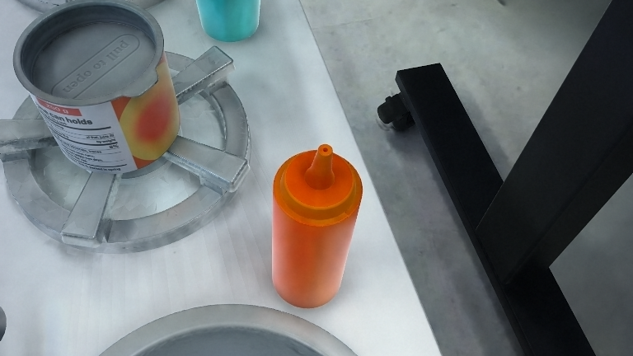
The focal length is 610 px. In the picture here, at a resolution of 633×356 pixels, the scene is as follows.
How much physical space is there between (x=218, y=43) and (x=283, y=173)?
183mm

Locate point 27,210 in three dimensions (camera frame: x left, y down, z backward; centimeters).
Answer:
(14.5, 1.6, -30.7)

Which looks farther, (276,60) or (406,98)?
(406,98)

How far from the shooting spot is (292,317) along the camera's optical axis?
0.295m

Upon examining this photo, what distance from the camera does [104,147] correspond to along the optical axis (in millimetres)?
286

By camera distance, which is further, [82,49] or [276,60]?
[276,60]

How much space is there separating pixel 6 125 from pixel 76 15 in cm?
7.2

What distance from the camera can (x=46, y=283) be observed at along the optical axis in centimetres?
29.9

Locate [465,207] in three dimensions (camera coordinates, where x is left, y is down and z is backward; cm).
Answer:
(-18.5, 3.6, -76.4)

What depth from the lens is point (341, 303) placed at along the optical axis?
11.94 inches

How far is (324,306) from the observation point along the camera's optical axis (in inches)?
11.89

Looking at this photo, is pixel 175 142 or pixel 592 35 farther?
pixel 592 35

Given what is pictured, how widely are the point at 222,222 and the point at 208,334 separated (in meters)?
0.059

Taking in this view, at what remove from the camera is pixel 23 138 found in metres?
0.314

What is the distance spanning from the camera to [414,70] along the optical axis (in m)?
0.881

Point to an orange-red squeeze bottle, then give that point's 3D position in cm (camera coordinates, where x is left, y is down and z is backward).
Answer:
[313,242], at (0.1, 2.5, -23.9)

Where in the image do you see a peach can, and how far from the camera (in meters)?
[152, 121], 0.290 meters

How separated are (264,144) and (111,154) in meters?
0.091

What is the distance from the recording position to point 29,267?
0.303 metres
